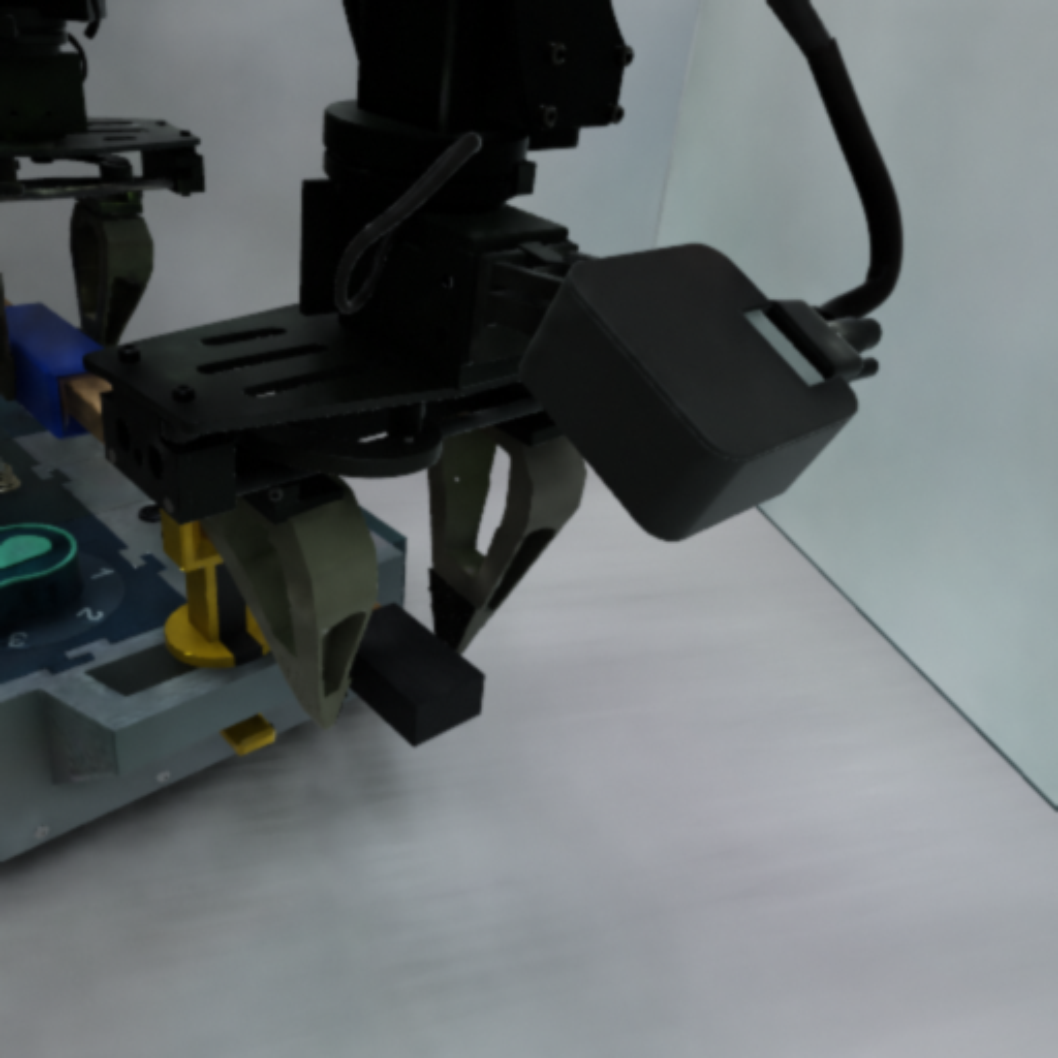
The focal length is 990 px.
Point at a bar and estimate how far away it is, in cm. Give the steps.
Pixel: (430, 685)
Edge pixels: (381, 716), (442, 640)
Size in pixels = sqrt((442 - 381)**2 + (716 - 640)**2) = 97 px
Real size ~ 2.9 cm
Depth = focal length * real size / size in pixels = 990 * 2.9 / 97 = 29.6 cm
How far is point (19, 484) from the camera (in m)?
0.49
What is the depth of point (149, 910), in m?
0.39
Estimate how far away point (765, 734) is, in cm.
52.3
